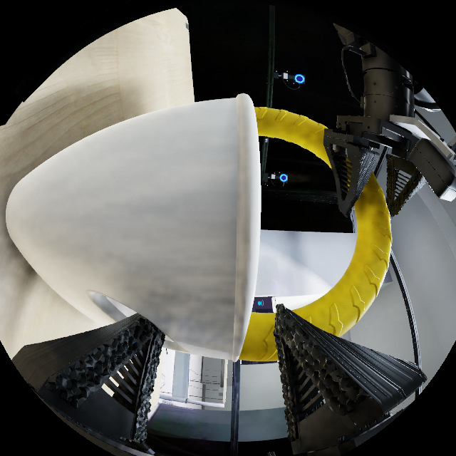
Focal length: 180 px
The axial distance from the jaws to the point at (281, 136) is 5.9in.
Measured from the camera, the point at (356, 177) is 4.5in away.
The point at (128, 64) sits 11.8in from the gripper's fingertips.
